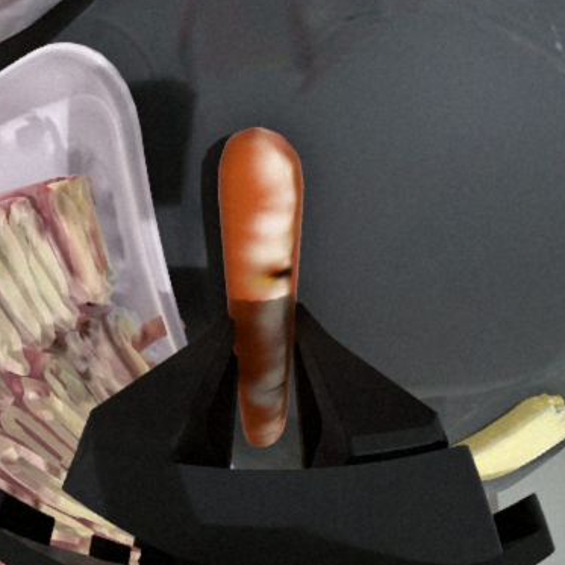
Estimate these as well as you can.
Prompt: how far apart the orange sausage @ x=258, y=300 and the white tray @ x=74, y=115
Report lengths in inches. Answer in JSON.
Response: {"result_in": 3.8}

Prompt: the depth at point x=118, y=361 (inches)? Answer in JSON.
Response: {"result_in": 5.2}

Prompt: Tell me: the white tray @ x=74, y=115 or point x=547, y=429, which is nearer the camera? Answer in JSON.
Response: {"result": "white tray @ x=74, y=115"}

